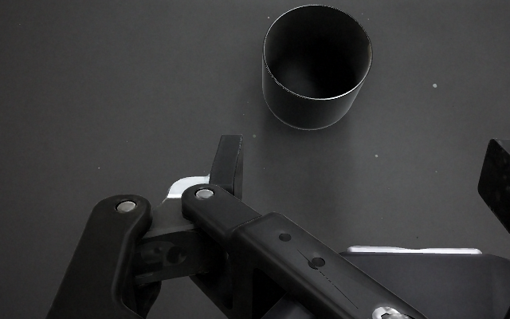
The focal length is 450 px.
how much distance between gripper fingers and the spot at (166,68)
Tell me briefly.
About 5.8 inches straight-line.

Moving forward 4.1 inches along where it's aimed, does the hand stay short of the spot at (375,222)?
No.

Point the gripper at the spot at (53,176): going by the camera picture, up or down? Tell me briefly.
Head down to aim at the spot at (53,176).

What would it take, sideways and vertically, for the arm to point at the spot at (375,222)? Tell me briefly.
1.1 inches to the right and 2.8 inches down to line up with the spot at (375,222).

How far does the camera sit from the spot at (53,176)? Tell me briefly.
Maybe 9.9 inches.

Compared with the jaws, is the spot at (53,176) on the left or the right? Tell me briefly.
Left.

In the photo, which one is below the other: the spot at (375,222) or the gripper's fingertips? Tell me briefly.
The spot at (375,222) appears below the gripper's fingertips in the photo.

